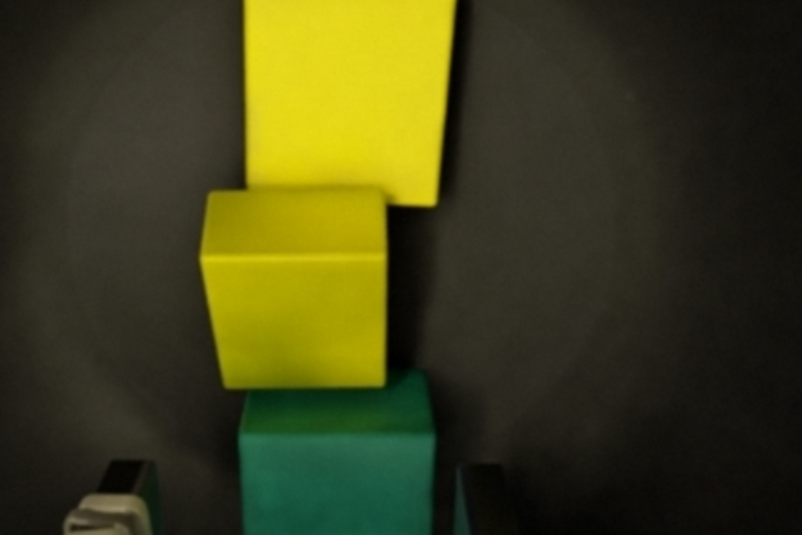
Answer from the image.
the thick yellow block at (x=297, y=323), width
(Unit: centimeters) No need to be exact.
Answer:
3 centimeters
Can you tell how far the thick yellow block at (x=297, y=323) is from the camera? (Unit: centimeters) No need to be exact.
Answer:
15 centimeters
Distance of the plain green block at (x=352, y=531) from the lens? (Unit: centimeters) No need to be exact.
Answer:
16 centimeters
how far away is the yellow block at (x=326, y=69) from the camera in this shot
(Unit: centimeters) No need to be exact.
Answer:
14 centimeters
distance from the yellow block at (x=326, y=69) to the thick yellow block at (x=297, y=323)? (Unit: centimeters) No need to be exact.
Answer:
4 centimeters
